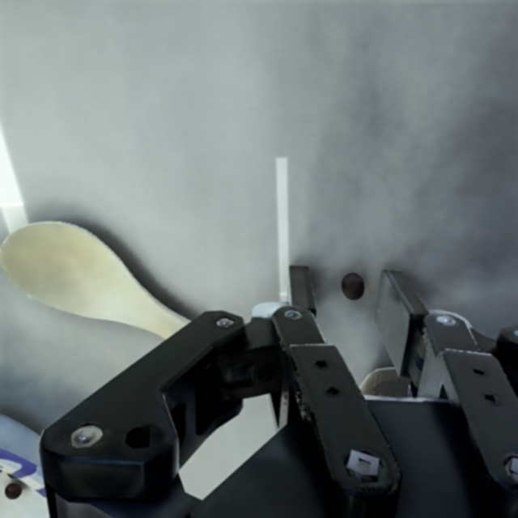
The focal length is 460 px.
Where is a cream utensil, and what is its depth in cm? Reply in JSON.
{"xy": [100, 286], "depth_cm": 17.1}
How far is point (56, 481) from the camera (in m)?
0.078
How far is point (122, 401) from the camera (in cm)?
8.8
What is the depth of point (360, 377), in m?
0.192
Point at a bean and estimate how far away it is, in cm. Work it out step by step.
Pixel: (351, 283)
Edges: (350, 272), (355, 300)
Size in pixels = √((355 − 350)² + (300 − 272)²) = 28 px
Physical size ≈ 1.1 cm
Distance = focal length × physical size ÷ size in pixels = 460 × 1.1 ÷ 28 = 18.1 cm
